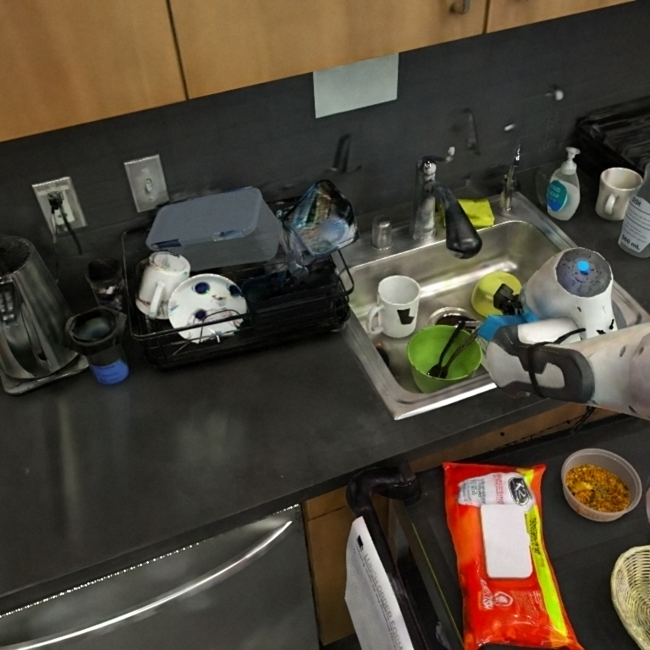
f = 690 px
(1) The white mug near (404, 316) and the black blue container near (95, 332): which one is nearer to the camera? Answer in JSON.
Solution: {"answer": "black blue container"}
(2) Quick check: the white mug near (404, 316) wider than 4.3 centimetres? Answer in JSON.
Solution: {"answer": true}
(3) How long is it, the white mug near (404, 316)? Report lengths in centimetres. Answer in JSON.
Solution: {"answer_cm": 13}
